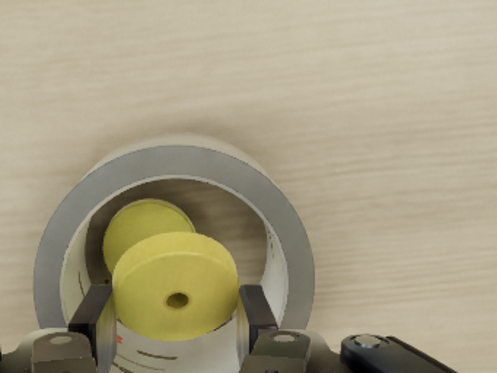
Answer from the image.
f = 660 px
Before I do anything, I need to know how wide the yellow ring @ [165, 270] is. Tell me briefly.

Best guess: 3.6 centimeters.

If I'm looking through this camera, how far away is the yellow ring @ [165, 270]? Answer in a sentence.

I'd say 18.2 centimeters.

